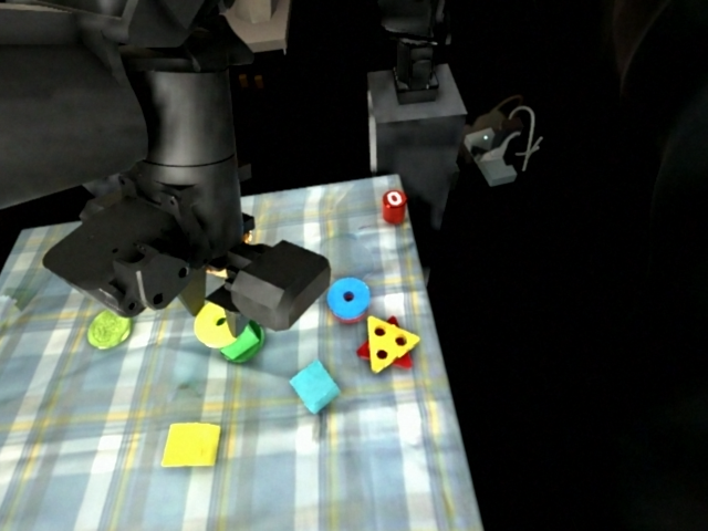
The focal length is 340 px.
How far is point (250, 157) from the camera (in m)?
1.265
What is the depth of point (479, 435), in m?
0.946
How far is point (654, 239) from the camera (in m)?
0.509
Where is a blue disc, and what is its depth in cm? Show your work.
Pixel: (362, 302)
Edges: (327, 298), (370, 298)
Span in pixels = 370 − 327 = 43 px
Real span ≈ 4.4 cm
Depth = focal length × real span / span in pixels = 340 × 4.4 / 43 = 34.8 cm
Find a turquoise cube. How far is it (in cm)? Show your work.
Pixel: (315, 388)
Edges: (302, 370), (327, 403)
Span in pixels = √((327 − 302)² + (403 − 370)²) = 41 px
Real span ≈ 3.8 cm
Depth = focal length × real span / span in pixels = 340 × 3.8 / 41 = 31.5 cm
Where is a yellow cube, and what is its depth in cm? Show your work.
Pixel: (196, 438)
Edges: (167, 444), (217, 444)
Span in pixels = 217 − 167 = 50 px
Real span ≈ 3.9 cm
Depth = focal length × real span / span in pixels = 340 × 3.9 / 50 = 26.5 cm
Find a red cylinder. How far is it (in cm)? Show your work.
Pixel: (397, 205)
Edges: (394, 190), (394, 224)
Span in pixels = 224 − 190 = 34 px
Real span ≈ 4.0 cm
Depth = focal length × real span / span in pixels = 340 × 4.0 / 34 = 40.0 cm
